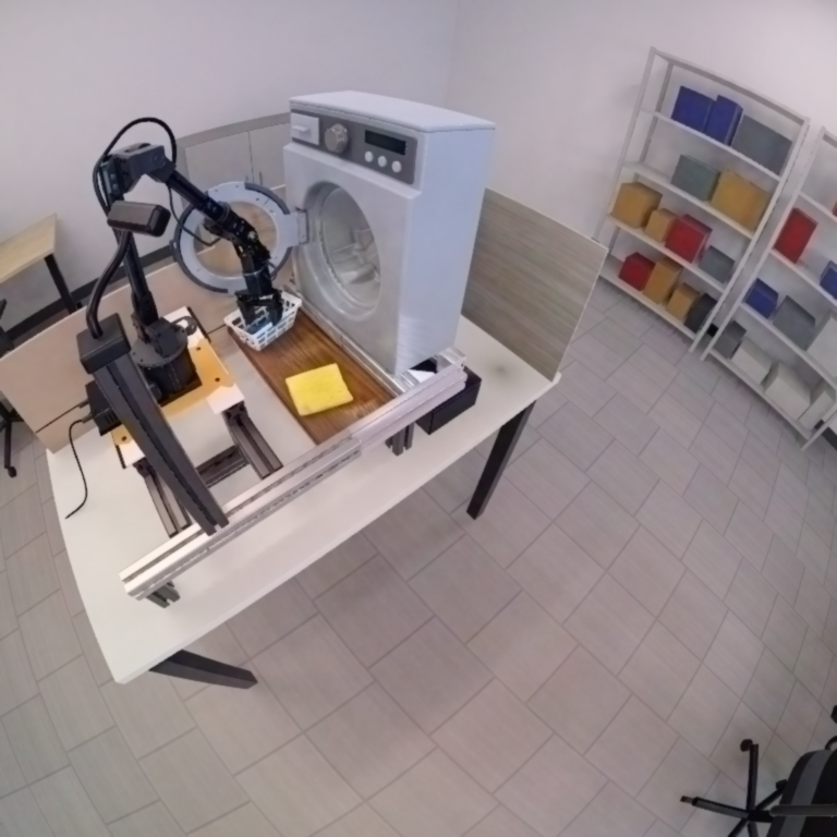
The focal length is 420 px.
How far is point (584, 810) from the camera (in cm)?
87.2
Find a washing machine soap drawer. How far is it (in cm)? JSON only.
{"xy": [306, 129], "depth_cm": 57.0}
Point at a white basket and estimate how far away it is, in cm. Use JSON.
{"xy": [287, 326], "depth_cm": 86.0}
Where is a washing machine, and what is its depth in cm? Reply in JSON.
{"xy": [426, 221], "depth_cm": 53.9}
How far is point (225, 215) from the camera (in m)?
0.528
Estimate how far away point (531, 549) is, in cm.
150.8
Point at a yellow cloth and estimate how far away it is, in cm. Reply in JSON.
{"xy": [327, 381], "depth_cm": 77.7}
